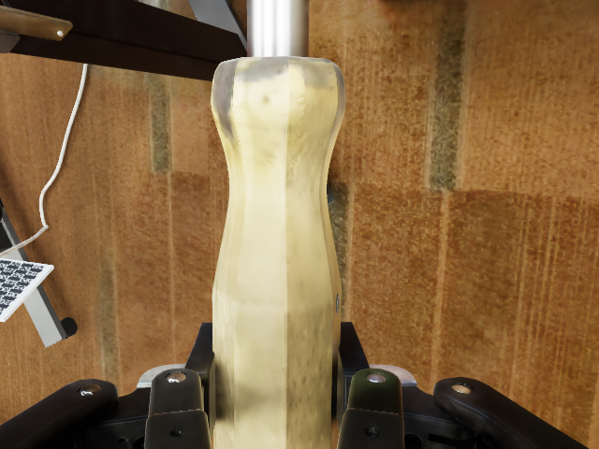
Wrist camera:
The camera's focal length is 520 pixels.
* **the foosball rod near (x=278, y=325)-to-surface at (x=36, y=368) depth gap (centimetres):** 127
* **est. distance the surface at (x=221, y=337) to the foosball rod near (x=278, y=325) (centimetres):** 2
* **the surface at (x=357, y=384) → the surface at (x=36, y=368) length (centimetres):** 152
* **estimated depth of the surface at (x=357, y=384) (centimetres):** 12
* **depth to the surface at (x=33, y=358) (centimetres):** 140
* **d(the surface at (x=498, y=399), the surface at (x=33, y=358)) (centimetres):** 154
* **estimated depth of the surface at (x=498, y=399) (centimetres):** 12
* **distance between the surface at (x=111, y=96) and the surface at (x=413, y=427) (centimetres):** 117
